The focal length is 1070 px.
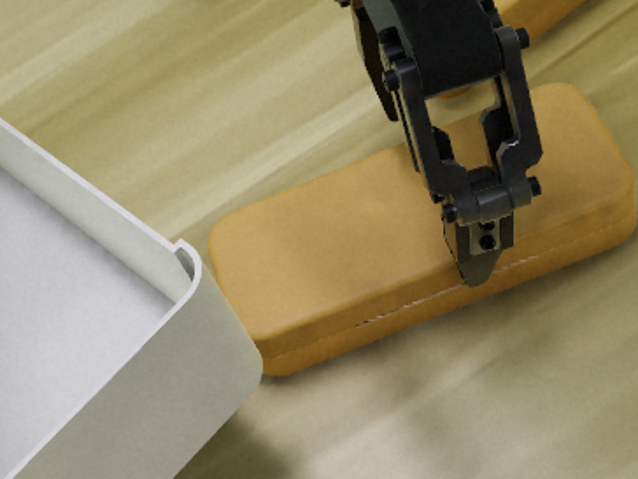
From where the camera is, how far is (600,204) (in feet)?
1.319

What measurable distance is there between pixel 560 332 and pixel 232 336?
0.145 meters

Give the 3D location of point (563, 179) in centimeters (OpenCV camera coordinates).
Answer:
(9.3, -2.3, 41.1)

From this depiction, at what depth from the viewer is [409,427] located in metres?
0.407

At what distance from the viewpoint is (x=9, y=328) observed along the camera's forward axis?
0.387 m

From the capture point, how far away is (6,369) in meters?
0.377

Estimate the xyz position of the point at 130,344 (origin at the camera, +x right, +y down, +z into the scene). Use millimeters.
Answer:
(-65, 36, 369)

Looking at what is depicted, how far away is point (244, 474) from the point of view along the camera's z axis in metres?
0.413

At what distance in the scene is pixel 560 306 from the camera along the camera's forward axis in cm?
41.9

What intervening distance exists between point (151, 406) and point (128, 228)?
0.058 meters

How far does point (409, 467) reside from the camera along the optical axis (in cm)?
39.7

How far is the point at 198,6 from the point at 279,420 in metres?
0.258

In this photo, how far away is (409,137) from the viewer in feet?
1.092

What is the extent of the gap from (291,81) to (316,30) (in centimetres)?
3.5

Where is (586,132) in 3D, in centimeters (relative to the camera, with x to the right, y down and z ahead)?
(10.4, -4.2, 42.1)

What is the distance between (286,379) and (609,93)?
7.40 inches

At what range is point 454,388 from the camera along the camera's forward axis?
0.411 m
